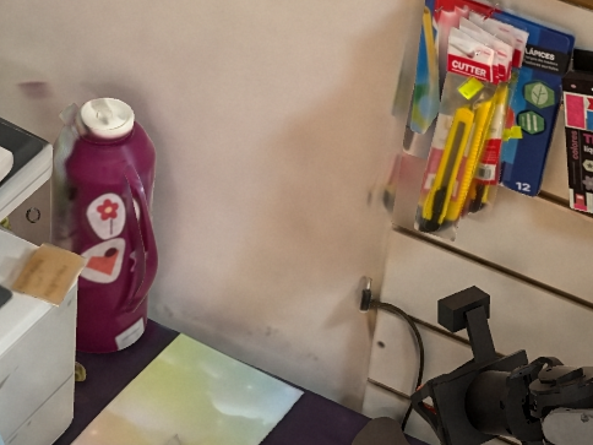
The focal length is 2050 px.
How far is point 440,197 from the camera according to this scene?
71.02 inches

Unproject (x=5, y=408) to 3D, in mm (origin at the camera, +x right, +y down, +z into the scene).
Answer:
(-268, 172, 1880)

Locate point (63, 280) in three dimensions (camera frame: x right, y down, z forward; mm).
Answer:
(-216, 53, 1898)

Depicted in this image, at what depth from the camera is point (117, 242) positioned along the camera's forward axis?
2.031 m

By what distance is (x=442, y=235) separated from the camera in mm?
1832

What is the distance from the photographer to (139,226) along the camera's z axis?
199.5 cm

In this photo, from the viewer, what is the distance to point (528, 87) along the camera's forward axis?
1788 millimetres

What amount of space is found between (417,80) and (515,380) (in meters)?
0.277

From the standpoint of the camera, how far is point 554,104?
1786mm

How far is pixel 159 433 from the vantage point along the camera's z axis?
2.039 meters

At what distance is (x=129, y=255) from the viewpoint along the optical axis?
2.050 meters

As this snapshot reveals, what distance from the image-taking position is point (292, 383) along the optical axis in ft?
6.947

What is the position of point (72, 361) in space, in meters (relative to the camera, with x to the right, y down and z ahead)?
(-0.216, 0.134, 1.975)
